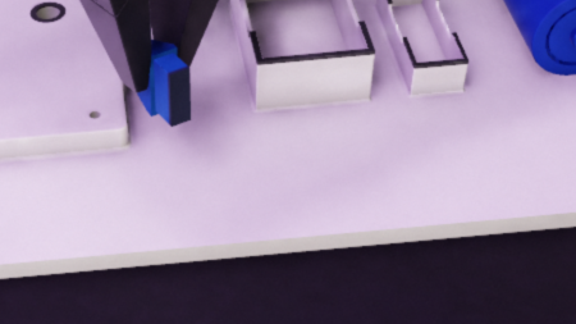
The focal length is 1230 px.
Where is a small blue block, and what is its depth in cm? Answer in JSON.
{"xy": [160, 97], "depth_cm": 36.2}
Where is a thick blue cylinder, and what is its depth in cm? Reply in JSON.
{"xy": [567, 19], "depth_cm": 39.8}
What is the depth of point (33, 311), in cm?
36.5
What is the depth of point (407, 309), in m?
0.356
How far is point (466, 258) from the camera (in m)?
0.368
